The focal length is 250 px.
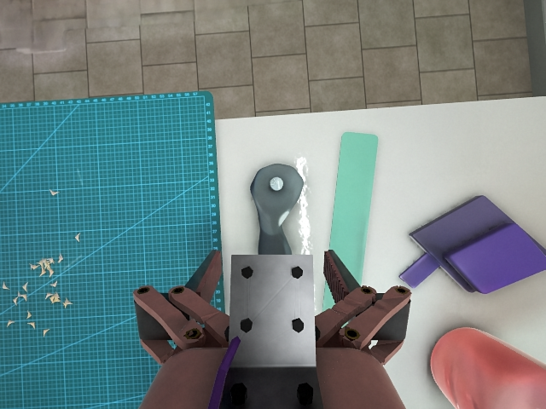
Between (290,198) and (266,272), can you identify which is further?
(290,198)

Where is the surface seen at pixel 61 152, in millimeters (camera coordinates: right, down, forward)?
(-254, -62, 301)

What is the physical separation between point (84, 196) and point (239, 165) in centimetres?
18.8

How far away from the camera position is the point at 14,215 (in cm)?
30.0

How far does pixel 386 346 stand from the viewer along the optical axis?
5.18 inches

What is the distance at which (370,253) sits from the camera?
11.74 inches

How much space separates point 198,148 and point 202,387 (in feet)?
0.87

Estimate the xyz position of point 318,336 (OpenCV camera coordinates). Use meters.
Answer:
(0.018, 0.052, 0.099)

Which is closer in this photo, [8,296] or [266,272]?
[266,272]

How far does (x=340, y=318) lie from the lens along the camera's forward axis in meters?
0.11

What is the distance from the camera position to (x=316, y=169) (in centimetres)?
30.1

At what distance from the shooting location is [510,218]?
0.29m

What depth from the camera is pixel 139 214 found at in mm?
298

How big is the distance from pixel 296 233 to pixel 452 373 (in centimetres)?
21.1

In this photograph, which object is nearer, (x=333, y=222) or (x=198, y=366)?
(x=198, y=366)

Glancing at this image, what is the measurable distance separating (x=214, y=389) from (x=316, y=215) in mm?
247

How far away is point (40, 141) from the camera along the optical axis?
0.30 meters
